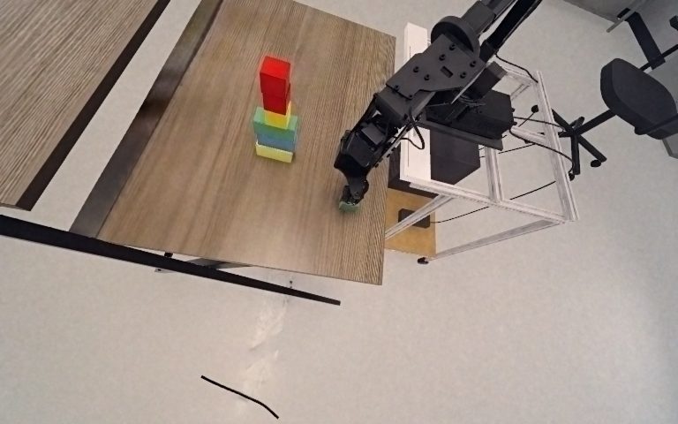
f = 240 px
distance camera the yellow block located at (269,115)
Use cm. approx. 33.2 cm
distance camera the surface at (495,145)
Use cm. approx. 58.6 cm
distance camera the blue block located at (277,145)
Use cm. approx. 39.6 cm
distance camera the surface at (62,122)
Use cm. approx. 24.8 cm
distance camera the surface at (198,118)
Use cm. approx. 42.4 cm
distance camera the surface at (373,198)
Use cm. approx. 45.2 cm
